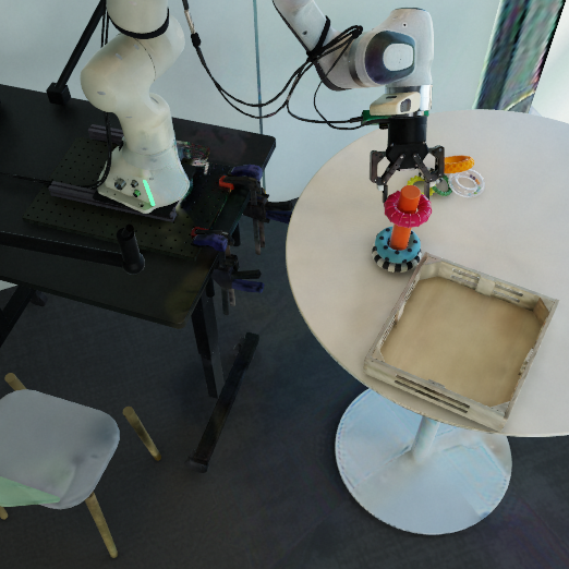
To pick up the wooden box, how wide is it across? 0.28 m
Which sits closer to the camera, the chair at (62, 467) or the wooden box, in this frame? the wooden box
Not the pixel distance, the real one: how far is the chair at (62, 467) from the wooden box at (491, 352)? 1.22 m
